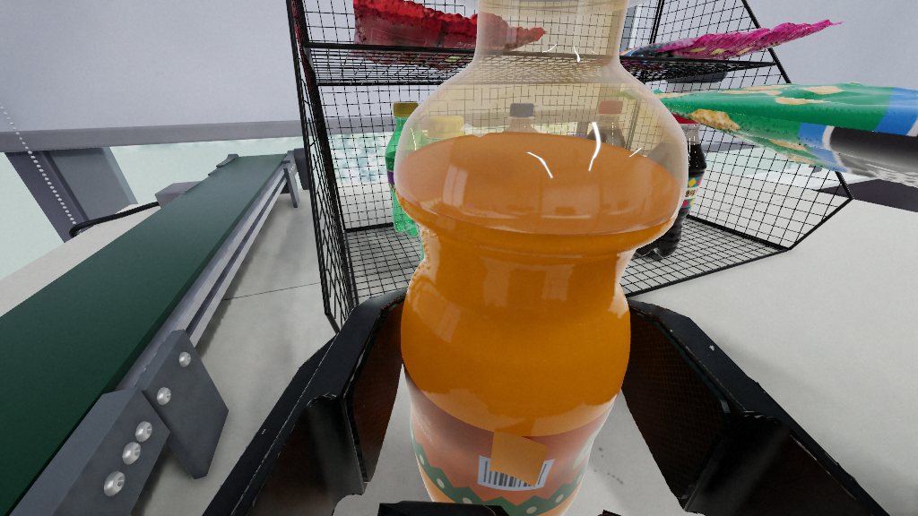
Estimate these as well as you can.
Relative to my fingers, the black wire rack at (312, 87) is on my left.
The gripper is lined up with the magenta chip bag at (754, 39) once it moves 25 cm right and 11 cm up.
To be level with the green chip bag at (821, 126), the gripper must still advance 4 cm.
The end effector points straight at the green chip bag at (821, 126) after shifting 11 cm right and 5 cm up.
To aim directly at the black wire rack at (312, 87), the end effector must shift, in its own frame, up.
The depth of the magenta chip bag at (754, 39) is 30 cm.
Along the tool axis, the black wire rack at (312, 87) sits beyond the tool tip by 16 cm.
